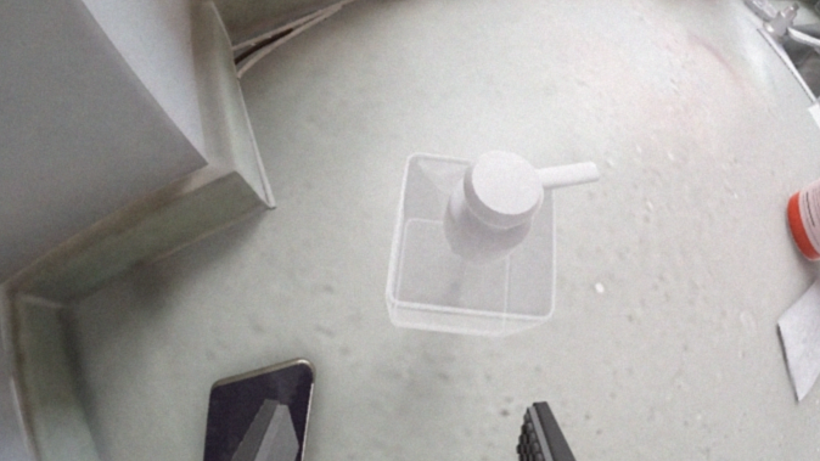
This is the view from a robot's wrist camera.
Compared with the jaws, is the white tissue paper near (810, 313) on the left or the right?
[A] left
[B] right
[B] right
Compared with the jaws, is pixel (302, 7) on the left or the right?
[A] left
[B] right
[A] left
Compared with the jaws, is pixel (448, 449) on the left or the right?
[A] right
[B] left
[A] right
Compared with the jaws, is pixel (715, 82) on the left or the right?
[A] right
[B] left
[A] right
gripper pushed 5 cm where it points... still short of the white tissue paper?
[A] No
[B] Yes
[B] Yes
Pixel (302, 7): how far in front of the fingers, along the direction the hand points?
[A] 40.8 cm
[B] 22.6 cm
[B] 22.6 cm
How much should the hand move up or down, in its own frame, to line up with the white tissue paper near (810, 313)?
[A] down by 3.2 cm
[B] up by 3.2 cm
[A] down by 3.2 cm
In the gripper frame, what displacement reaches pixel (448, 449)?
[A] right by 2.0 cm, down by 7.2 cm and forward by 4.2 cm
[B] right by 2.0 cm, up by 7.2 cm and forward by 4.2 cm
[A] right by 2.0 cm, down by 7.2 cm and forward by 4.2 cm
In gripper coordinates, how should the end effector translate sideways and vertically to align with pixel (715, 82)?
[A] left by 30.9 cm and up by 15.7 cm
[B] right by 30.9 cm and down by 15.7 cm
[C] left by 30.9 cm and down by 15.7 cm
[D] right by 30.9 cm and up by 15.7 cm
[D] right by 30.9 cm and up by 15.7 cm
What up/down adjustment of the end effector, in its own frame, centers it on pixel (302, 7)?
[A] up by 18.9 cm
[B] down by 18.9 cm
[A] up by 18.9 cm
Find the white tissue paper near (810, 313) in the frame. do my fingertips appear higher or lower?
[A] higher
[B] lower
[B] lower
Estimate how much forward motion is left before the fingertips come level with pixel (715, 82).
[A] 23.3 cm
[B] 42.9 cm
[A] 23.3 cm
